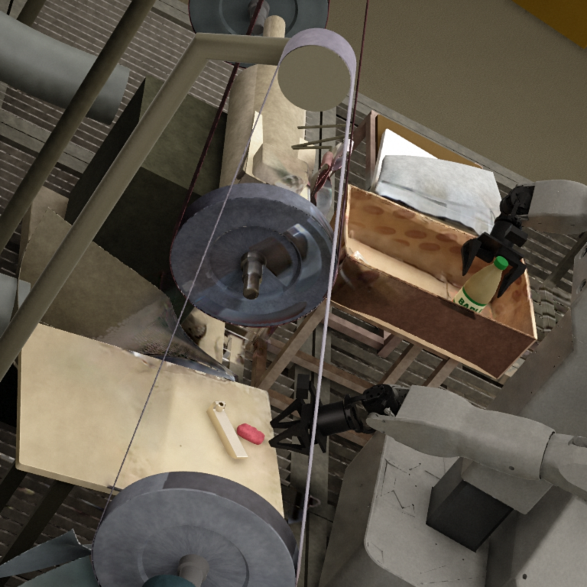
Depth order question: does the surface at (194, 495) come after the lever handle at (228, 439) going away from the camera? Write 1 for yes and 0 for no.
0
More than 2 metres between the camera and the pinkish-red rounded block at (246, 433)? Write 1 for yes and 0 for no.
1
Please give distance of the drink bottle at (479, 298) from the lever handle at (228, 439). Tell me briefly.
roughly 0.84 metres
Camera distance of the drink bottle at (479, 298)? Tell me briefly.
Around 4.15 metres.
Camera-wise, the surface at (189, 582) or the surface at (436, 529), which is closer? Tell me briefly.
That's the surface at (189, 582).
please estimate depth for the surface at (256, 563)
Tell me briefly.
Around 3.04 metres.
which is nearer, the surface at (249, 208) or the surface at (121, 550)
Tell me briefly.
I'd say the surface at (121, 550).
